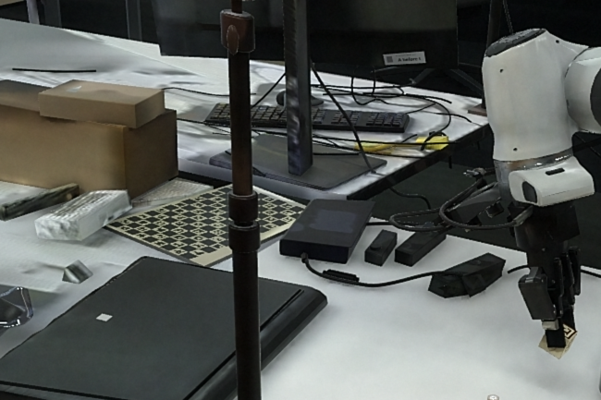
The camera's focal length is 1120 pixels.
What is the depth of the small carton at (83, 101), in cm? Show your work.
Real size ≈ 21.8 cm
Opposite edges: (38, 96), (165, 110)
Apparent size = √((165 − 38)² + (110 − 96)²) = 128 px
Depth = focal length × real size ÷ apparent size = 1120 × 21.8 ÷ 128 = 190.8 cm
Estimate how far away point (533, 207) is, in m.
1.245
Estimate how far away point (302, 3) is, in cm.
194.6
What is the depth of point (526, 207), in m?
1.270
